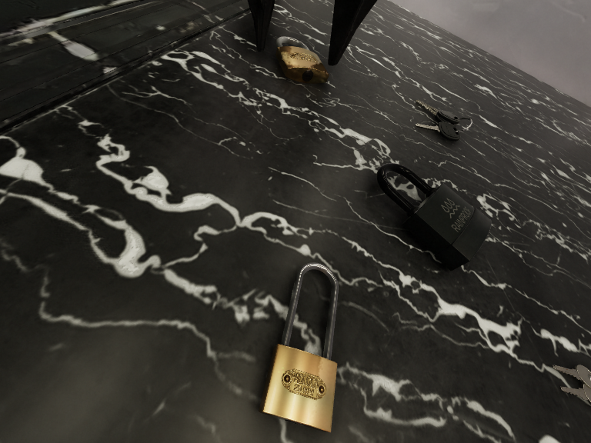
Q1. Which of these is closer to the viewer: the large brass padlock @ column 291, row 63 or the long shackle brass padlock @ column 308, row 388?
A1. The long shackle brass padlock.

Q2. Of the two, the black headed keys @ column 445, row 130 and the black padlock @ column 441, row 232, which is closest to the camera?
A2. The black padlock.

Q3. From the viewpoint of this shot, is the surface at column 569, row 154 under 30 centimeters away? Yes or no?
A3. No.

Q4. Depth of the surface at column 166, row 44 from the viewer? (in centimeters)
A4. 24.3 centimeters.

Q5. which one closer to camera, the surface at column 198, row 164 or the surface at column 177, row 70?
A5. The surface at column 198, row 164.

